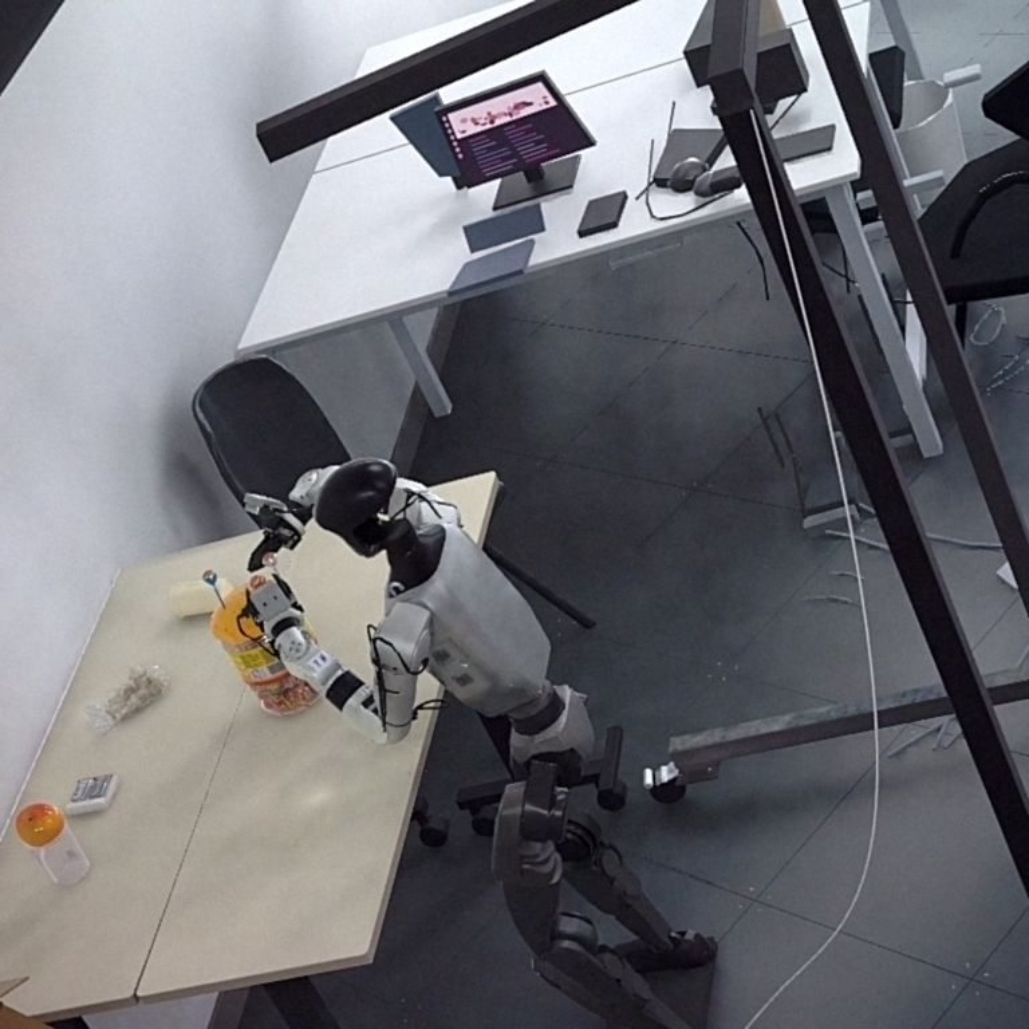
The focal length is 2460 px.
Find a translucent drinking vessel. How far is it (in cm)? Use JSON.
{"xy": [59, 863], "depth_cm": 403.4}
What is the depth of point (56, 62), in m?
5.15
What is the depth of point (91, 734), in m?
4.41
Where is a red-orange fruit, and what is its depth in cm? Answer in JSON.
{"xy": [43, 817], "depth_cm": 400.4}
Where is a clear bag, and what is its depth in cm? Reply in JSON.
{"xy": [118, 698], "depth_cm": 442.6}
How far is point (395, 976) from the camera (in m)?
4.82
